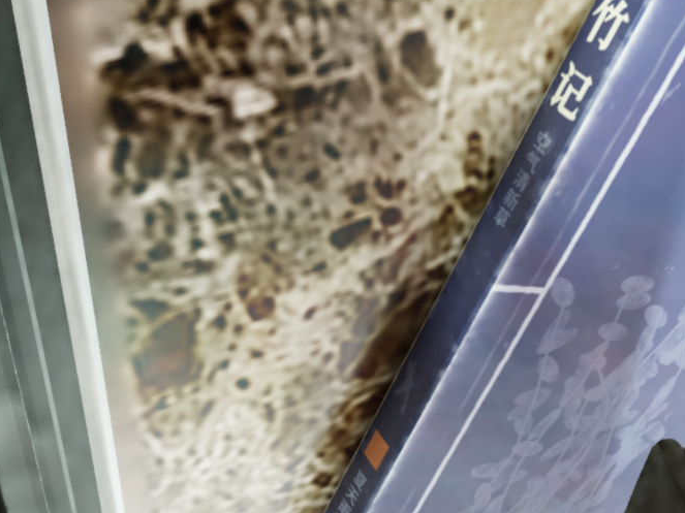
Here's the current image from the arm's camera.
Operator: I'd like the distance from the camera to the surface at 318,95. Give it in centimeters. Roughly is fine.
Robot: 11 centimeters.
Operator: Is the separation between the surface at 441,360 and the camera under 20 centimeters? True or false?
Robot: True.
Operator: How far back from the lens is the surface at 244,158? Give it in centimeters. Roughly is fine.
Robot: 11 centimeters.
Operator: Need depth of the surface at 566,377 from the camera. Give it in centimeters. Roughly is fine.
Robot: 15 centimeters.
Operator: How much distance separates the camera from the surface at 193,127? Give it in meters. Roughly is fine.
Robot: 0.11 meters.
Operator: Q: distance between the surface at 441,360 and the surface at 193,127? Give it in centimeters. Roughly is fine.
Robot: 5 centimeters.
